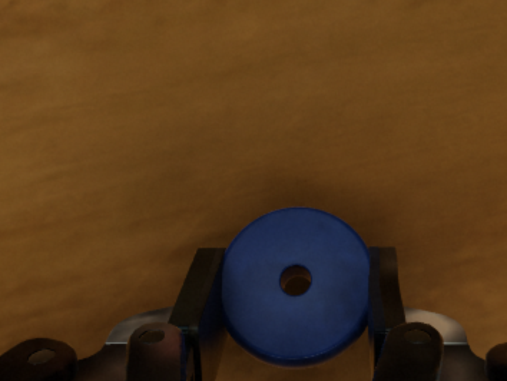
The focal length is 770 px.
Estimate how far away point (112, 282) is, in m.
0.212
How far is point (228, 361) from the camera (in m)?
0.212
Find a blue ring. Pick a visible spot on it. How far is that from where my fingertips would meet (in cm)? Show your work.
Where the fingertips would meet: pixel (298, 279), depth ~ 19.3 cm
Blue ring: pixel (267, 337), depth ~ 17.5 cm
Forward = object depth - fingertip depth = 17.5 - 19.3 = -1.8 cm
Right of the fingertips ~ -0.6 cm
Down from the fingertips ~ 1.0 cm
Straight-line distance = sqrt(forward**2 + right**2 + down**2) = sqrt((-1.8)**2 + (-0.6)**2 + 1.0**2) = 2.1 cm
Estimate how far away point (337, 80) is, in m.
0.211
